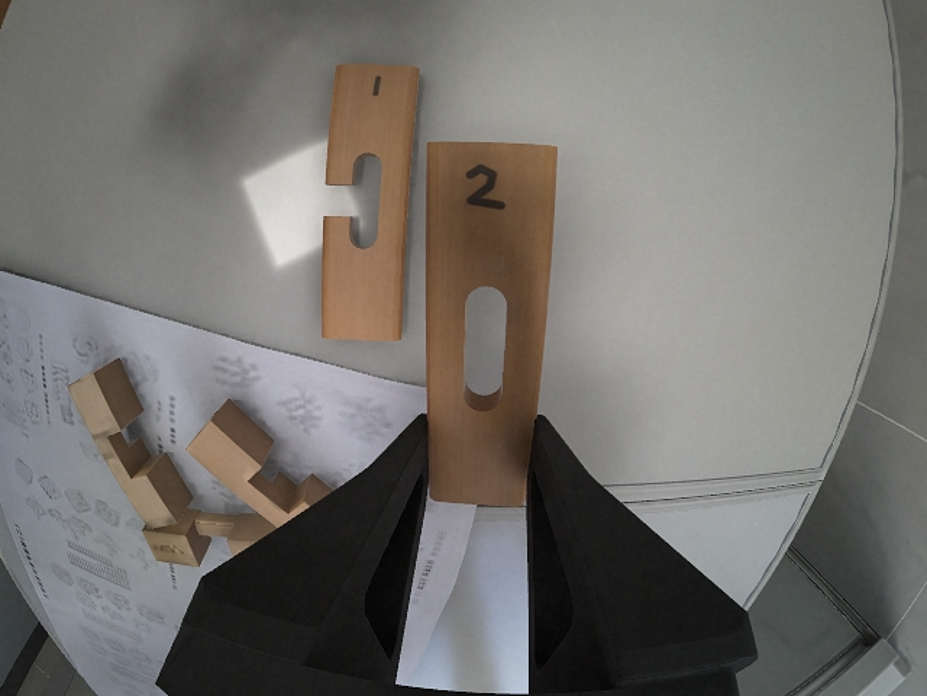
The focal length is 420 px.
Question: Camera distance of the slotted wooden bar at x=501, y=251 (millimeters)?
Answer: 87 millimeters

Question: Do you know how wide the slotted wooden bar at x=501, y=251 is (millimeters)?
Answer: 27 millimeters

Question: For the log: distance between the notched wood stick at x=238, y=454 and the notched square bar at x=142, y=479 (millimeters)?
Answer: 50 millimeters

Question: camera to the notched square bar at x=142, y=479 distance pls
Report lengths in millimeters.
Answer: 129 millimeters

